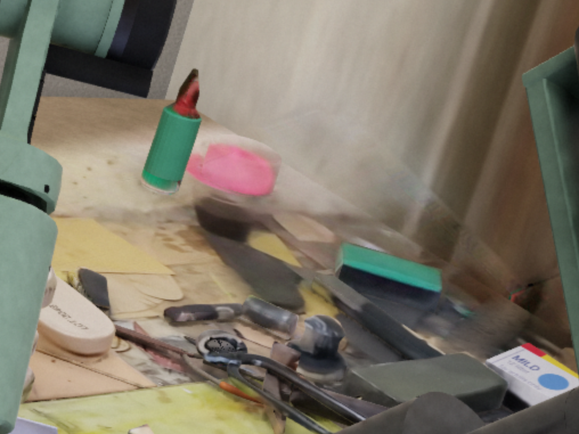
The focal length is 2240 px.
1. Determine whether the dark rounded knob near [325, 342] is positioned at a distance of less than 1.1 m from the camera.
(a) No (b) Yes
a
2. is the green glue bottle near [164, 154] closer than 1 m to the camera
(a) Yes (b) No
b
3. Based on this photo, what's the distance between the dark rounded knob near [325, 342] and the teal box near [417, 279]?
0.3 m
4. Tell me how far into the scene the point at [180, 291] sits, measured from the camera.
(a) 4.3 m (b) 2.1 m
b
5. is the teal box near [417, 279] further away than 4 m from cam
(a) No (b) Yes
a
